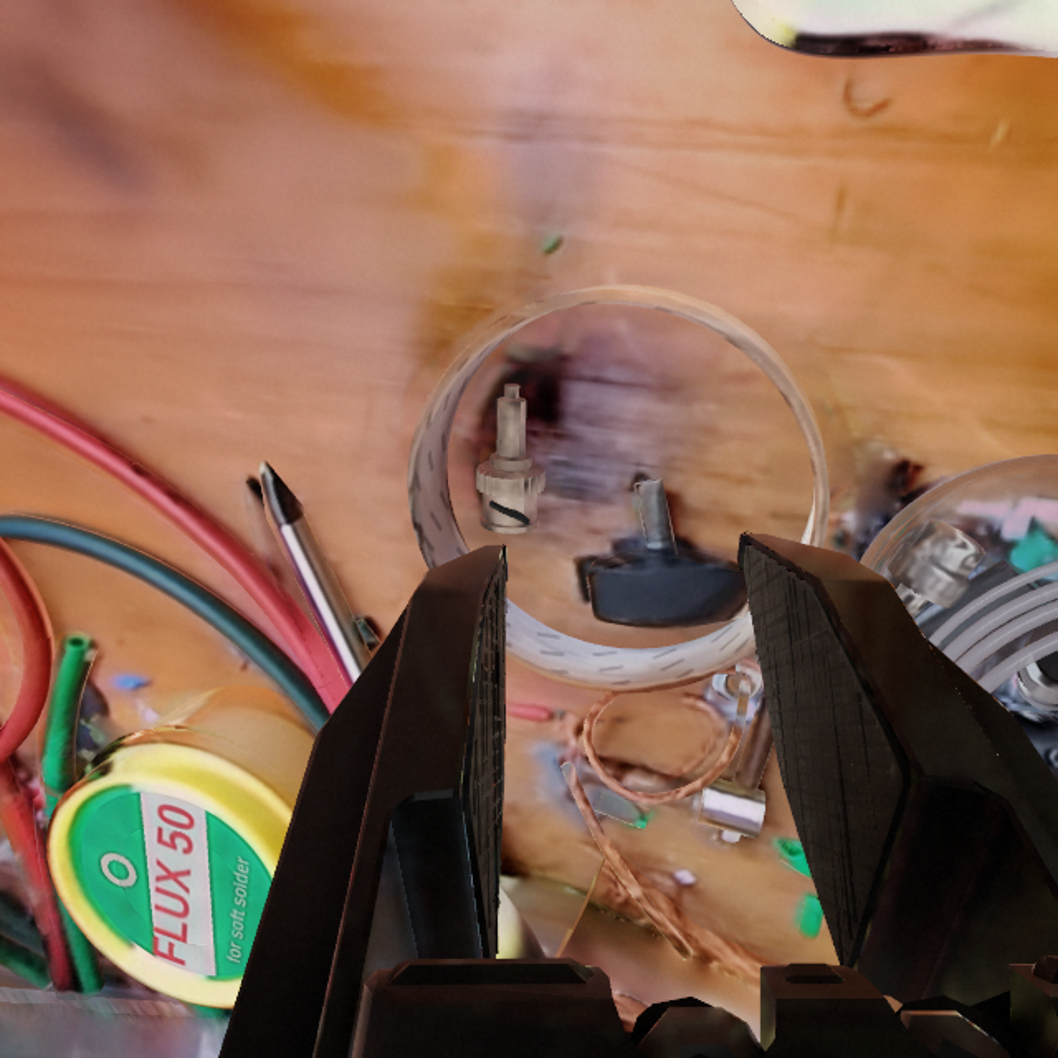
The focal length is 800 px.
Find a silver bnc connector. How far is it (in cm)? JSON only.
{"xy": [513, 513], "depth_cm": 16.9}
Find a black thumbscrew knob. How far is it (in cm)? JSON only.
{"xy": [662, 574], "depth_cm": 16.7}
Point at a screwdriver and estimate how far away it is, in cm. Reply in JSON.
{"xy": [344, 643], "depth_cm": 19.1}
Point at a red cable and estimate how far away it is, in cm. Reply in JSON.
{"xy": [309, 653], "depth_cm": 20.1}
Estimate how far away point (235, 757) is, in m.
0.188
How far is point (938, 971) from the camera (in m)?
0.066
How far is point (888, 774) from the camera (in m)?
0.062
